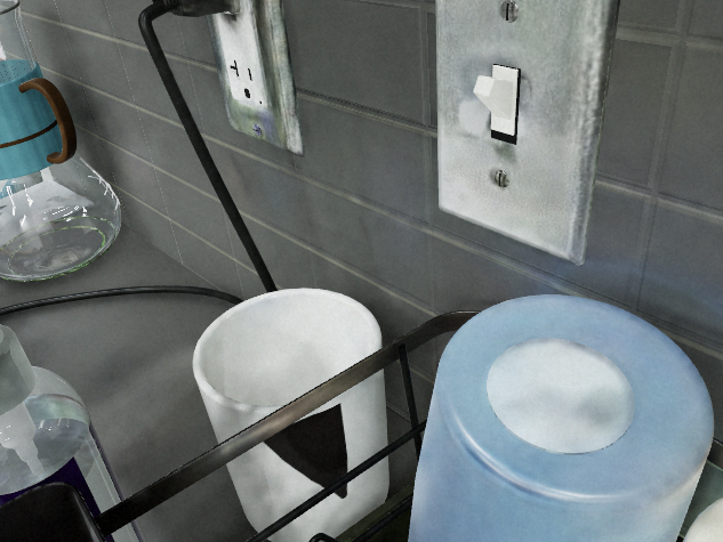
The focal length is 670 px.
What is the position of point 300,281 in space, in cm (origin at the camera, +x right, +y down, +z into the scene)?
(-3.9, 0.7, 42.3)

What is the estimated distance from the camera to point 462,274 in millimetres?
303

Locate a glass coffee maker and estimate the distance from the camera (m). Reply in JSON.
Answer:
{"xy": [41, 216], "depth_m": 0.537}

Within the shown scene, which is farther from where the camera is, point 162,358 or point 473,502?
point 162,358

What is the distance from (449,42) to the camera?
0.802 ft

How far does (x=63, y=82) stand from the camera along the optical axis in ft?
1.935

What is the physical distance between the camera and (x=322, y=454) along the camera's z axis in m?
0.292

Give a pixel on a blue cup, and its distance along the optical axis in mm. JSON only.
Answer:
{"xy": [581, 394], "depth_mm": 173}

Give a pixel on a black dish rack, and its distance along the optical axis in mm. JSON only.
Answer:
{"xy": [411, 338], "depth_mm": 275}

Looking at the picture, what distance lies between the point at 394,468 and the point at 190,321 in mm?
213

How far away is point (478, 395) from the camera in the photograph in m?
0.176

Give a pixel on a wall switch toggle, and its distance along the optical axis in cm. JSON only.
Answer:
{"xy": [487, 86], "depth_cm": 22.5}

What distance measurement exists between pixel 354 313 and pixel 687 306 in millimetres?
154

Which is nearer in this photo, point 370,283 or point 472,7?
point 472,7

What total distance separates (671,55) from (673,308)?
0.084 meters

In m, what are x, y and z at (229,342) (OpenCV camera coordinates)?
(-0.067, 0.037, 0.336)

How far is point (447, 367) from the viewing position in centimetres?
18.2

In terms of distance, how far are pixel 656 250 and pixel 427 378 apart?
16.5 centimetres

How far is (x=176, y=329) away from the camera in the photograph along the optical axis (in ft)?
1.637

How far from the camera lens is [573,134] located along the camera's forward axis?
223 millimetres

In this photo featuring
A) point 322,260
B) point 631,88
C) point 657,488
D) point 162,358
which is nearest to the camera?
point 657,488
